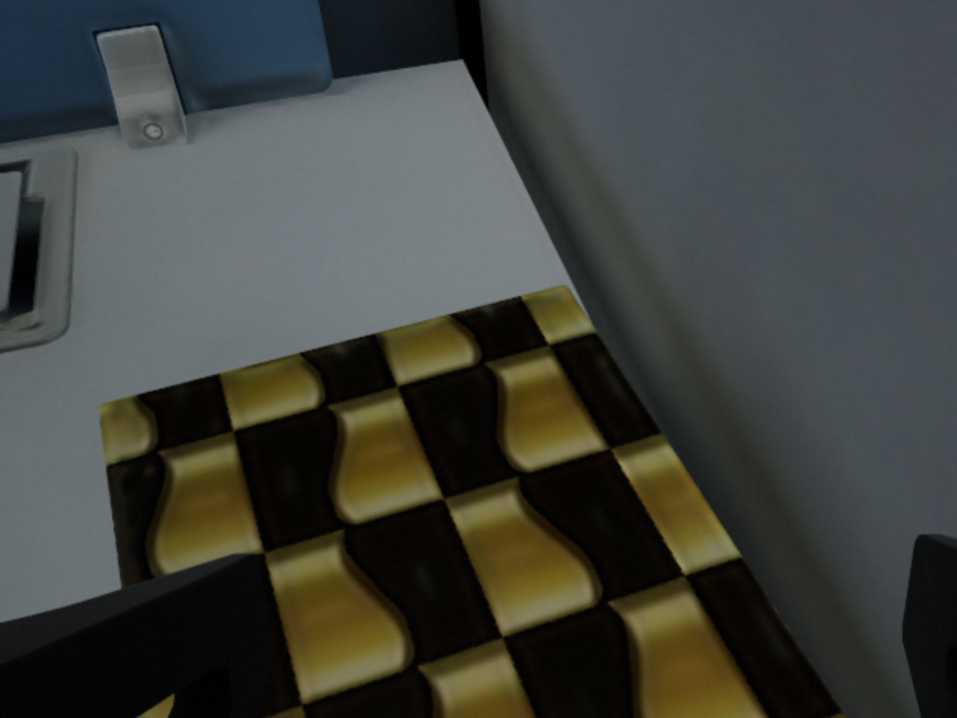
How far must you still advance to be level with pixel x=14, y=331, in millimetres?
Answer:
roughly 308 millimetres
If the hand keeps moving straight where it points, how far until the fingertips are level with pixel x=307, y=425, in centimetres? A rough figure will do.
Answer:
roughly 18 centimetres
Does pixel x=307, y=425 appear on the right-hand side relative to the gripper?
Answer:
no
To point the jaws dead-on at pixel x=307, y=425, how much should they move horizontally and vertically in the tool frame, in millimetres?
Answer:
left 80 millimetres, down 56 millimetres
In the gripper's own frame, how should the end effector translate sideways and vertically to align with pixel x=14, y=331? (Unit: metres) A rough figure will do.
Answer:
left 0.23 metres, down 0.07 metres
